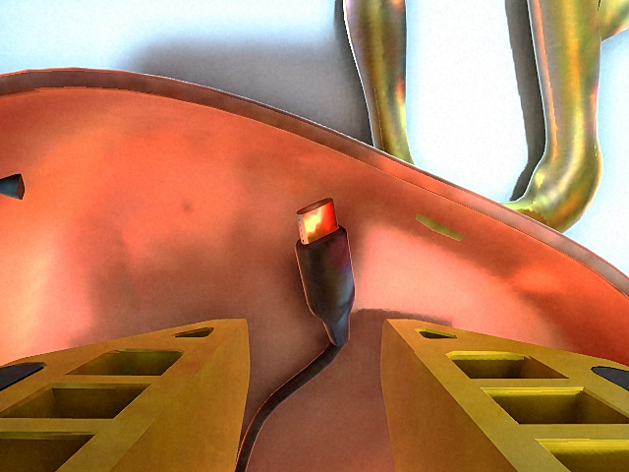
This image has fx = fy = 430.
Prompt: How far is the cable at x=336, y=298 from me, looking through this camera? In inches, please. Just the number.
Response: 3.4

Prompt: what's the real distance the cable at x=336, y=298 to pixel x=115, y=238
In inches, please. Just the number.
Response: 1.9

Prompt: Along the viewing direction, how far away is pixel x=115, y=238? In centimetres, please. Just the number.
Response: 9.0

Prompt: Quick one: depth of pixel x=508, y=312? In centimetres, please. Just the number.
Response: 9.3

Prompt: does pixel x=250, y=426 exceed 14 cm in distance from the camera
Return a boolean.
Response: False

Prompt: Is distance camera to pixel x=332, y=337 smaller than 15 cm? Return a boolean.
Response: True

